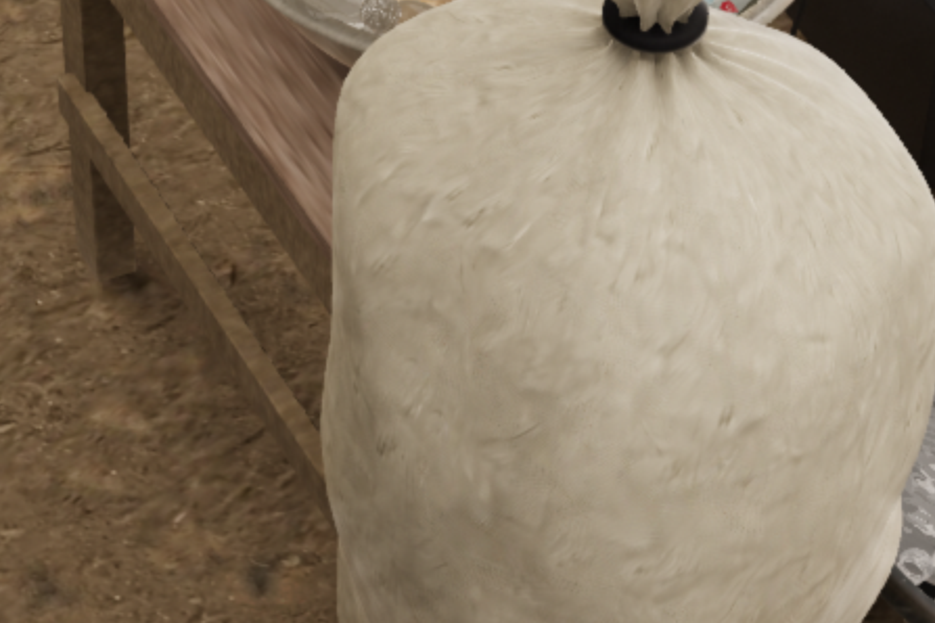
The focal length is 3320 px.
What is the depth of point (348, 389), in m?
2.401
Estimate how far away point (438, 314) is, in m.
2.307
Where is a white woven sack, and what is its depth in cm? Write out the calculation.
Position in the image: (569, 368)
Edge pixels: (322, 394), (928, 421)
Span in the image = sqrt((928 - 322)**2 + (421 - 394)**2) = 607 px
Actual span ~ 43.9 cm
Depth = focal length * actual span / span in the image = 3320 * 43.9 / 607 = 240.1 cm
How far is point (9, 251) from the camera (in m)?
3.361
